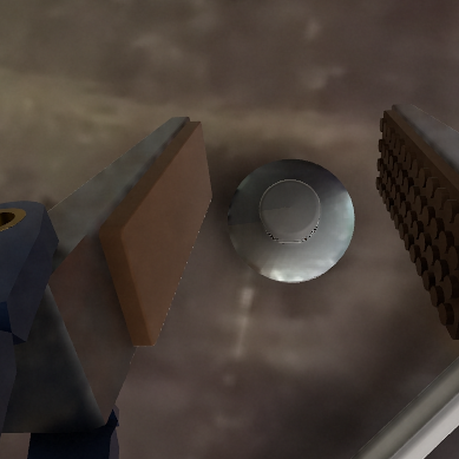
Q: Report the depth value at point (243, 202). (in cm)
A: About 11.4 centimeters
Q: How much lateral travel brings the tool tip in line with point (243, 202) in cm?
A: Left by 1.3 centimeters
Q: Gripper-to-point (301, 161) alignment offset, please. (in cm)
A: Right by 0.3 centimeters, down by 0.7 centimeters
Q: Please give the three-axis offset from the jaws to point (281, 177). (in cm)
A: Left by 0.2 centimeters, down by 1.1 centimeters, forward by 1.1 centimeters
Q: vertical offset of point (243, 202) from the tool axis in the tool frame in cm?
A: Down by 1.6 centimeters
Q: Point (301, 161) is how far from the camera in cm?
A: About 11.6 centimeters
